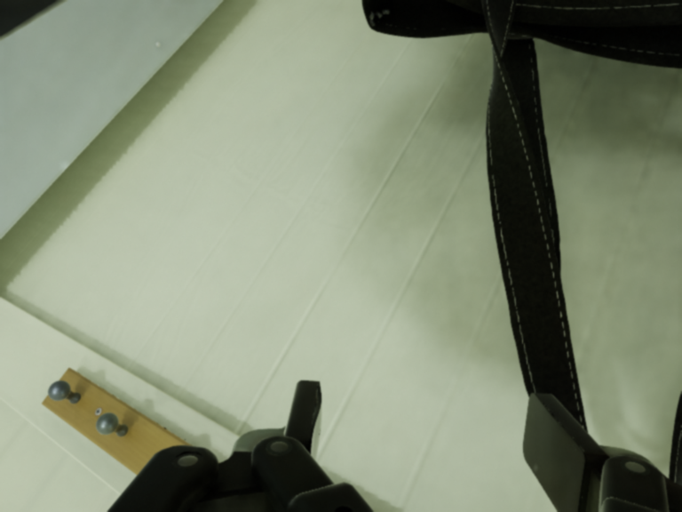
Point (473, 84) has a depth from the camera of 0.631 m.
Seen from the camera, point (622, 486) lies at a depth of 0.107 m.
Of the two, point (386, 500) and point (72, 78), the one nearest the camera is point (386, 500).
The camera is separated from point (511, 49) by 0.436 m.
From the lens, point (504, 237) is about 0.316 m away.
